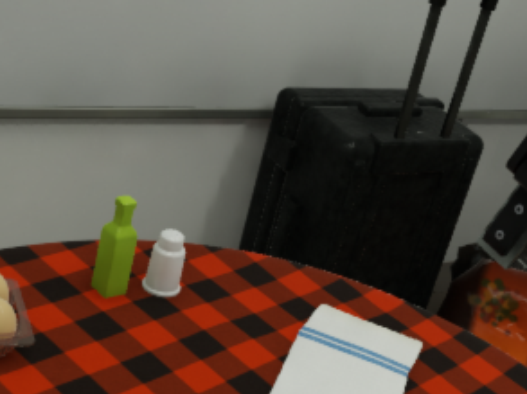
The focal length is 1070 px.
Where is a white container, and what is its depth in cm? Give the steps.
Location: (162, 277)
Edge pixels: (159, 296), (170, 228)
Span in pixels = √((170 - 159)² + (296 - 228)²) = 69 px
Actual span ≈ 8.0 cm
Depth = focal length × actual span / span in pixels = 1070 × 8.0 / 69 = 124.1 cm
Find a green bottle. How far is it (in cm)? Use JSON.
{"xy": [112, 236], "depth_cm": 116.4}
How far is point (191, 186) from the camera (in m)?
2.316
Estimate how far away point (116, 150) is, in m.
2.154
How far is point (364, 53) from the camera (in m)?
2.391
